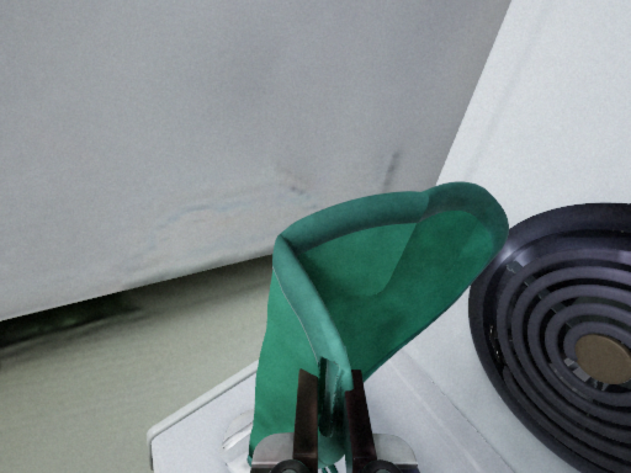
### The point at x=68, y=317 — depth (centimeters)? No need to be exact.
53 centimeters

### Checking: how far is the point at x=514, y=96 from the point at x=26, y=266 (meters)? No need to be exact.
0.47 meters

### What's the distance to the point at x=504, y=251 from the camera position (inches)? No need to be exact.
11 inches

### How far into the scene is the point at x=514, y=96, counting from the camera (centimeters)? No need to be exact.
24 centimeters

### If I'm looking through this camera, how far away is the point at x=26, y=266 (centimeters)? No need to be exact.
38 centimeters

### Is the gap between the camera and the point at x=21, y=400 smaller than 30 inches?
yes

